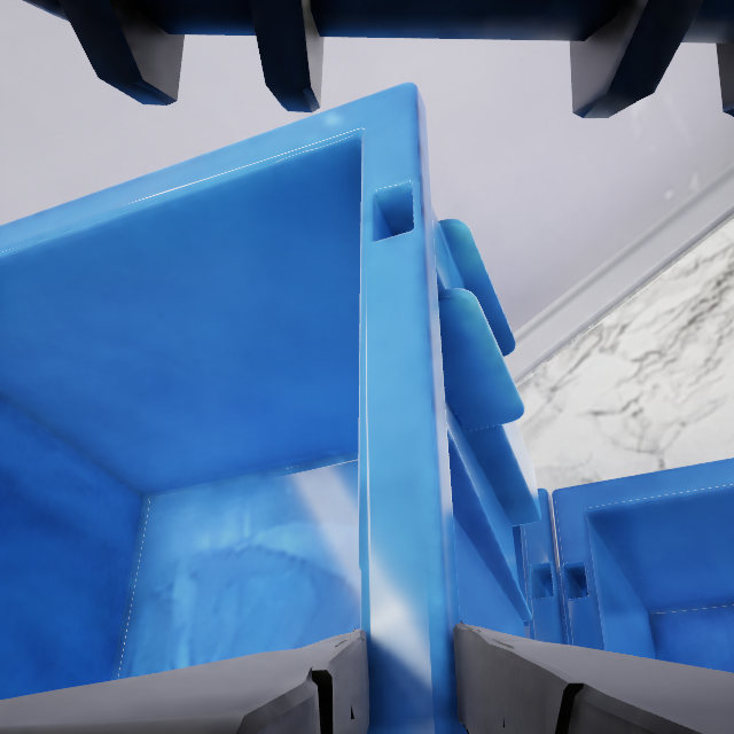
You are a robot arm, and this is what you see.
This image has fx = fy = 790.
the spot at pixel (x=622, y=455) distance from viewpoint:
41.4 centimetres
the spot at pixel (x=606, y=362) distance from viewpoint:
44.9 centimetres
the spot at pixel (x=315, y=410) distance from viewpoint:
22.8 centimetres
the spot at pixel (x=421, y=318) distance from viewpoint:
11.8 centimetres
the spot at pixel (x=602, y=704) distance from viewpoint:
4.2 centimetres
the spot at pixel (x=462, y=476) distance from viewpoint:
13.9 centimetres
